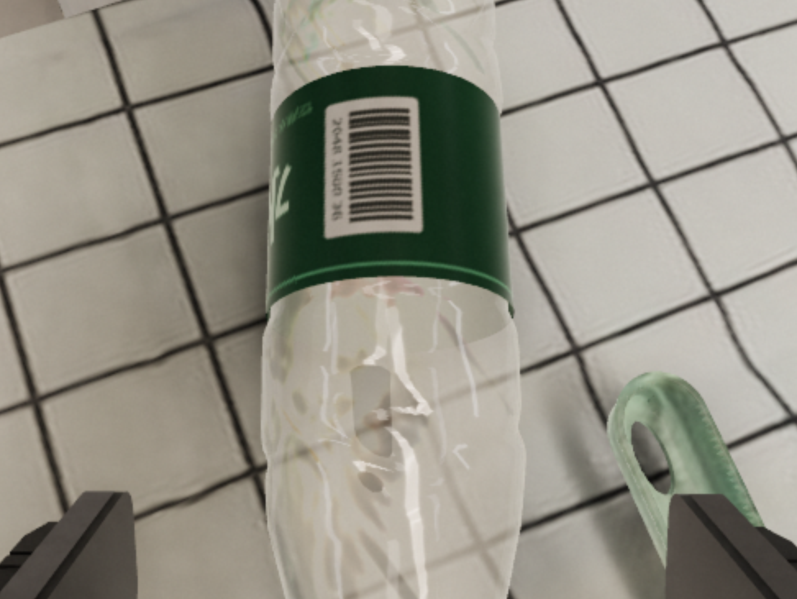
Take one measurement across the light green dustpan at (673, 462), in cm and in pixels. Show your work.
Actual span ~ 2.5 cm
Edge pixels: (626, 484), (723, 440)
Span in the image = sqrt((723 - 626)**2 + (484 - 440)**2) = 107 px
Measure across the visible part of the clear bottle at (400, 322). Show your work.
Actual span ~ 5.7 cm
Edge pixels: (264, 331), (512, 315)
Span in the image = sqrt((512 - 264)**2 + (331 - 315)**2) = 249 px
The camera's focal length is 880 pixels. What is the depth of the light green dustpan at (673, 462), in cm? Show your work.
Depth = focal length * actual span / span in the image = 880 * 2.5 / 107 = 20.6 cm
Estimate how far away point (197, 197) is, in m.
0.258
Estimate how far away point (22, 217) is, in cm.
25.0
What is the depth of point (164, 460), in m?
0.231
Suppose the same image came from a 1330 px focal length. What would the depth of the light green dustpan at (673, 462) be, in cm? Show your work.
Depth = focal length * actual span / span in the image = 1330 * 2.5 / 107 = 31.1 cm
